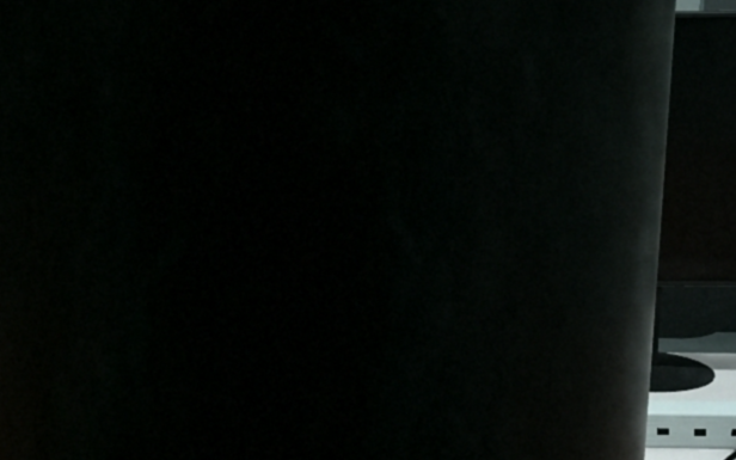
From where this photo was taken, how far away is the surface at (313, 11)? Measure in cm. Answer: ~8.4 cm.
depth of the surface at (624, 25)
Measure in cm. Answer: ~9.7 cm.
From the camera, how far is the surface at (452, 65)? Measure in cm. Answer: ~8.7 cm.
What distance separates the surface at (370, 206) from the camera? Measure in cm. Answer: ~8.7 cm.
